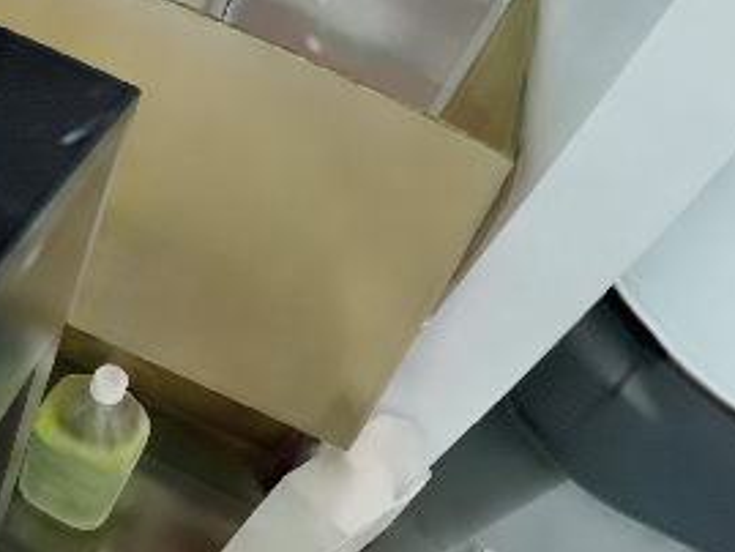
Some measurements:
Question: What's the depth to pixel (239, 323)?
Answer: Approximately 63.0 cm

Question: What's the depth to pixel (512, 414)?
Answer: Approximately 114.3 cm

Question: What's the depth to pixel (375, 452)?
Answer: Approximately 71.7 cm

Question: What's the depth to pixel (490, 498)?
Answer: Approximately 103.1 cm

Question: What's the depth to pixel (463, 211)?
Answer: Approximately 59.7 cm

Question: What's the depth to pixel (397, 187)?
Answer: Approximately 59.1 cm

